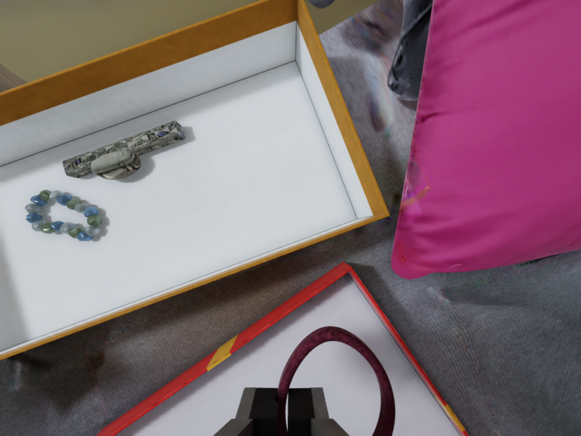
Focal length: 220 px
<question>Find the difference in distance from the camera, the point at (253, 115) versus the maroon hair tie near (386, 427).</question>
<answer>~12.6 centimetres.</answer>
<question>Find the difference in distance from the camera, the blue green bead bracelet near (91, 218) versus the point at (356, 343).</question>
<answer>~11.1 centimetres.</answer>
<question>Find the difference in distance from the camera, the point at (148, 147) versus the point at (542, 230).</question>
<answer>~5.5 centimetres.</answer>
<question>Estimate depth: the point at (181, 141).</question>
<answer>~21.1 centimetres.</answer>
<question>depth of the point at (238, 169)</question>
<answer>~20.9 centimetres.</answer>
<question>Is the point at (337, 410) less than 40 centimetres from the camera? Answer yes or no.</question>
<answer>Yes.</answer>
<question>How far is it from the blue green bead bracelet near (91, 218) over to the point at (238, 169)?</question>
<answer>~13.9 centimetres.</answer>
